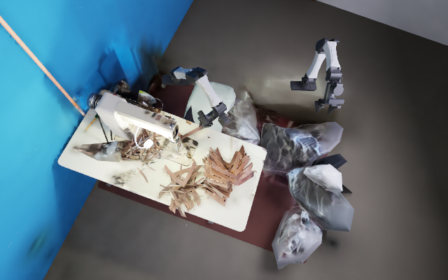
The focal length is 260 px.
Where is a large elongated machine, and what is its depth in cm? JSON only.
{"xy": [114, 111], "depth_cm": 132.5}
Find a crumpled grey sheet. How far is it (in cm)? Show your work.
Pixel: (112, 152)
Edges: (102, 142), (103, 160)
Apparent size = √((103 − 102)² + (160 − 142)²) = 18 px
Actual size ≈ 11.9 cm
Depth = focal length × actual size ÷ apparent size = 260 × 11.9 ÷ 18 = 171.9 cm
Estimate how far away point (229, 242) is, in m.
2.24
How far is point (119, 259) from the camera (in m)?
2.11
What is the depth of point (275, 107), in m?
2.76
